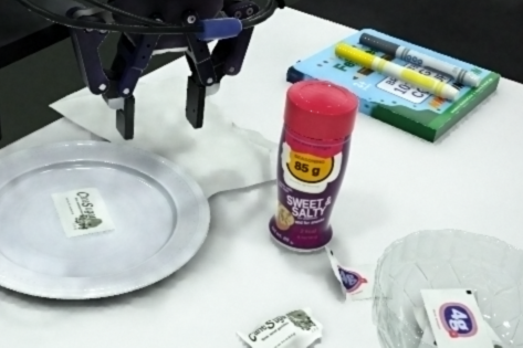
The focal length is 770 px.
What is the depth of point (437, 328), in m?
0.49
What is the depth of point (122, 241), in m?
0.56
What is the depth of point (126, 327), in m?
0.49
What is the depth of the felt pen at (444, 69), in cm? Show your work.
Real size ≈ 9.4 cm
Endpoints: (395, 51), (479, 82)
Apparent size = sqrt((479 - 395)^2 + (82 - 51)^2) = 90 px
Depth = focal length * real size / apparent size = 770 * 9.4 / 90 = 80.4 cm
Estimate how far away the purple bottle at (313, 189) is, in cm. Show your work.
Real size ≈ 4.4 cm
Endpoints: (276, 184), (338, 194)
Apparent size = sqrt((338 - 276)^2 + (194 - 184)^2) = 63 px
Depth = focal length * real size / apparent size = 770 * 4.4 / 63 = 53.8 cm
